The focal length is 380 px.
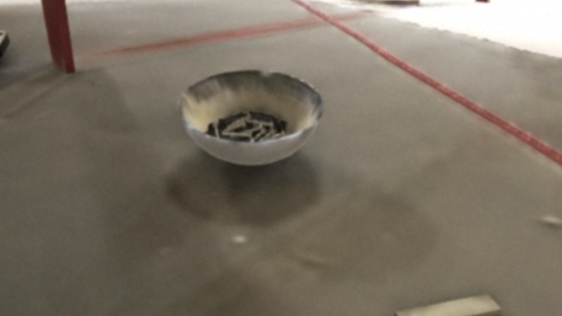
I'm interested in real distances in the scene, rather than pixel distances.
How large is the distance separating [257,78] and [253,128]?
0.161ft

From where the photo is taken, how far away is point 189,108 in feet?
0.869

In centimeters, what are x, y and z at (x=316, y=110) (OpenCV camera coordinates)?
(2.5, -3.3, 26.1)

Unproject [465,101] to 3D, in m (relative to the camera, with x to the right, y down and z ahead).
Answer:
(0.181, -0.055, 0.364)

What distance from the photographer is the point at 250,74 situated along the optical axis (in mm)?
294

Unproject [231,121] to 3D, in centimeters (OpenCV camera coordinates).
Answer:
(-3.5, -2.7, 28.0)

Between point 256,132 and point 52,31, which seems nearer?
point 256,132

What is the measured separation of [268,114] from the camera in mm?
293

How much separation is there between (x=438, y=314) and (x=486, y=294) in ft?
0.093

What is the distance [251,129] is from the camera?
0.266m

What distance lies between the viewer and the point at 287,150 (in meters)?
0.235

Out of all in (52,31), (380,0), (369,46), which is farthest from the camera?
(380,0)

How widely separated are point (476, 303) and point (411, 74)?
32.4cm

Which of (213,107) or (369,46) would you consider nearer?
(213,107)

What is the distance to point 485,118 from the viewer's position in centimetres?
34.1

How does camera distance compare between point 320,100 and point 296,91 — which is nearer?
point 320,100

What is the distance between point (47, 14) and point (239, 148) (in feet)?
0.922

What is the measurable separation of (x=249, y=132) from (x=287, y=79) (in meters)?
0.055

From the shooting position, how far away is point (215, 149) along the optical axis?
23.0 cm

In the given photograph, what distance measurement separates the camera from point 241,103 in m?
0.296

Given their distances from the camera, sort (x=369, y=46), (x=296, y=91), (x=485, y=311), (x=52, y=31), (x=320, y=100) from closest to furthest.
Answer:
(x=485, y=311), (x=320, y=100), (x=296, y=91), (x=52, y=31), (x=369, y=46)

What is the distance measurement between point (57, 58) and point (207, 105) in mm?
210

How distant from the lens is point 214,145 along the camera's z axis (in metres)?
0.227
